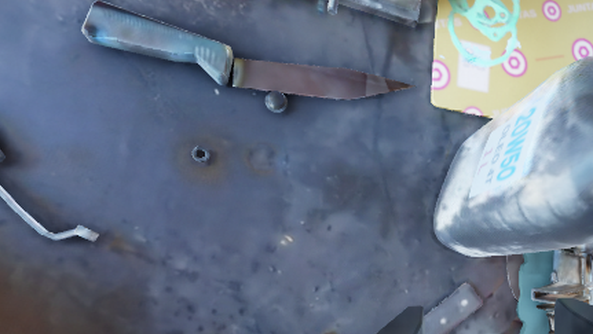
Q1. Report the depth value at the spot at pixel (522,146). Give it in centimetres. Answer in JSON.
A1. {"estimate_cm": 21.7}

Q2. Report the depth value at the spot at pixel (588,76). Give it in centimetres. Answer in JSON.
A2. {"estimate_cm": 19.2}

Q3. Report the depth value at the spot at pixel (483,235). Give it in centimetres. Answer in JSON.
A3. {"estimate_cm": 26.0}

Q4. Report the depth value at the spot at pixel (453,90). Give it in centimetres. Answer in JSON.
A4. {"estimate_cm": 36.7}

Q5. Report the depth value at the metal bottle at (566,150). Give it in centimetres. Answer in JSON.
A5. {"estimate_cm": 17.6}

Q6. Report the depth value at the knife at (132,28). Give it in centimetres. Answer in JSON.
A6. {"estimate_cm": 36.4}

